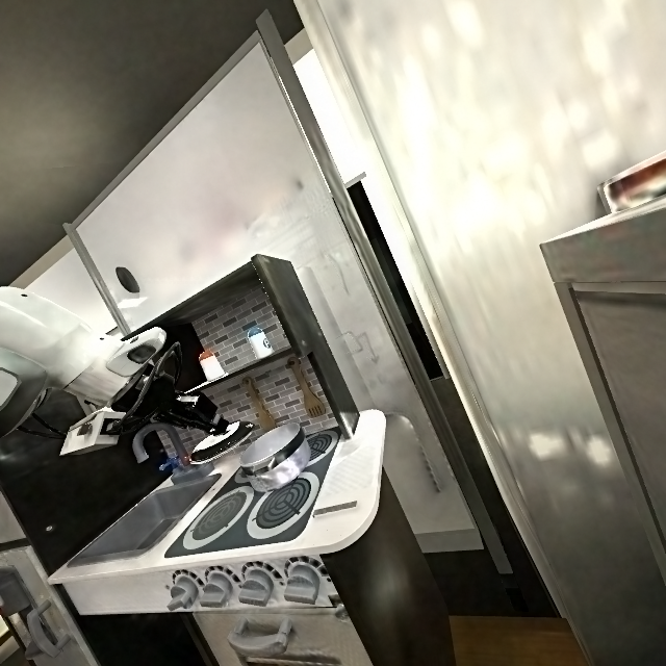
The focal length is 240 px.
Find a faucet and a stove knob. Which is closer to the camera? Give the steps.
Faucet: pixel (172, 433), depth ≈ 60.4 cm
Stove knob: pixel (258, 582), depth ≈ 30.8 cm
Compare the depths: 30.8 < 60.4
Closer to the camera: stove knob
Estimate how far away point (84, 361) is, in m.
0.31
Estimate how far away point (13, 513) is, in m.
0.46
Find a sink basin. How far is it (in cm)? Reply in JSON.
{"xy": [126, 544], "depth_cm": 53.9}
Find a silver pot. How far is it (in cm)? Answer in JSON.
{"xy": [278, 446], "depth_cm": 51.3}
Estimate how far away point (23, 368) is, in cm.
27.1
